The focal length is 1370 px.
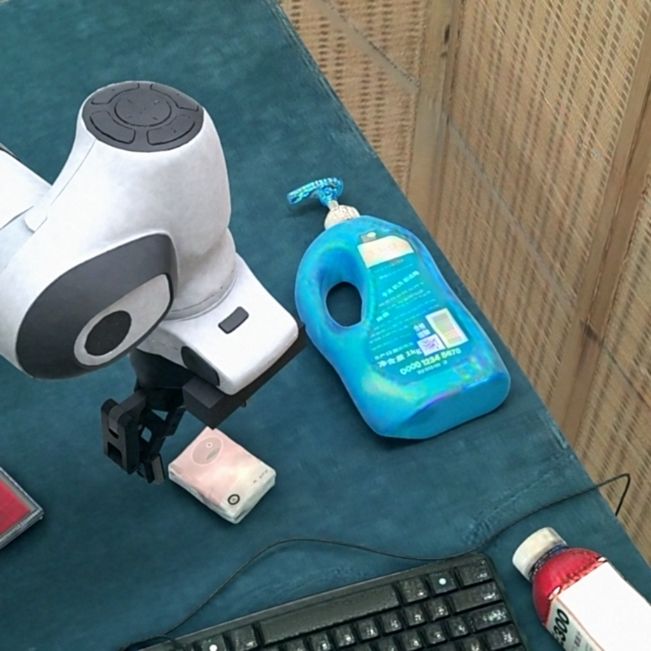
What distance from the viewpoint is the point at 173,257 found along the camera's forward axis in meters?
0.794

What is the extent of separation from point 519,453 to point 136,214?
0.511m

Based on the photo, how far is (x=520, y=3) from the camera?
1.637 m

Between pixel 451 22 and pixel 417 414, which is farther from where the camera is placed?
pixel 451 22

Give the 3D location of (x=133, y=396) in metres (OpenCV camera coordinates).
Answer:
(-0.133, 0.049, 0.942)

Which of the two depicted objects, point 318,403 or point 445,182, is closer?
point 318,403

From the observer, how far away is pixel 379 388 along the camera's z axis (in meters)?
1.137

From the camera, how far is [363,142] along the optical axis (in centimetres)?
139.9

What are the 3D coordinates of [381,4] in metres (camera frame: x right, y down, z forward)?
(0.075, -0.434, 1.846)

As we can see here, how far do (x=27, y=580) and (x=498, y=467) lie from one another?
1.307ft

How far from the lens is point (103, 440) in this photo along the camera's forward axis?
960 mm

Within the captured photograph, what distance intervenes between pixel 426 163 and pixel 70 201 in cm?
137.3

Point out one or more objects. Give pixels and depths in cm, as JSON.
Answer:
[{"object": "blue pump bottle", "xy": [402, 391], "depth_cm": 113.2}, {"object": "small rectangular pack", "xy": [240, 488], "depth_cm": 111.6}]

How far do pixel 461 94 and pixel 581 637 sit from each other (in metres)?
1.060

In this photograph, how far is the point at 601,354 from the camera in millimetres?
1652

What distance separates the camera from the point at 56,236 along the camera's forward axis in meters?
0.752

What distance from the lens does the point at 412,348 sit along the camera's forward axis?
3.789ft

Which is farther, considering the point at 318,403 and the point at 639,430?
the point at 639,430
